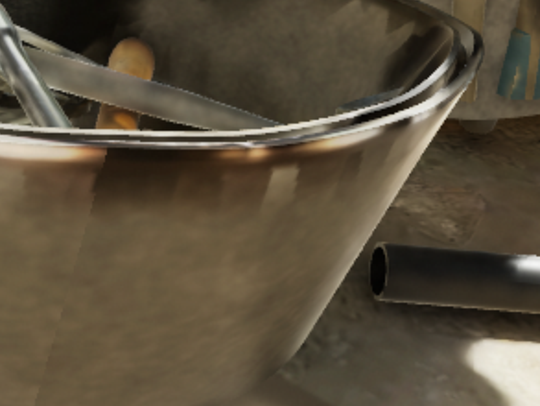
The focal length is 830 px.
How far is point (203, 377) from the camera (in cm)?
33.5
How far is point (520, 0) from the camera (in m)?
0.562
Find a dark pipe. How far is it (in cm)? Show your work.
Location: (430, 277)
Edge pixels: (499, 309), (503, 253)
Apparent size = √((503 − 499)² + (309 − 253)²) = 56 px
Actual size ≈ 3.0 cm
Distance from the camera = focal length × actual size ÷ apparent size = 830 × 3.0 ÷ 56 = 44.5 cm
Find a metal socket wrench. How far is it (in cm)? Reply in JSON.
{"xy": [13, 67], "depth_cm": 44.4}
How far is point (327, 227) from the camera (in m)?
0.313
